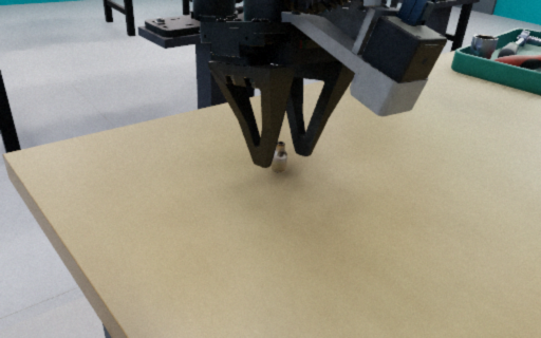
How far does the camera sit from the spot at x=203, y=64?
About 70.2cm
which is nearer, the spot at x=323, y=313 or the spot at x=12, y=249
The spot at x=323, y=313
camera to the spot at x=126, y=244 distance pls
About 27.0cm
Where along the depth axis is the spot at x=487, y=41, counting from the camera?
About 59.0cm
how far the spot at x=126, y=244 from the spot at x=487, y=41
About 53.4cm
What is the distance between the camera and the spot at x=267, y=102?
About 28.7cm
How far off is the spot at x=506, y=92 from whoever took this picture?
About 54.5cm
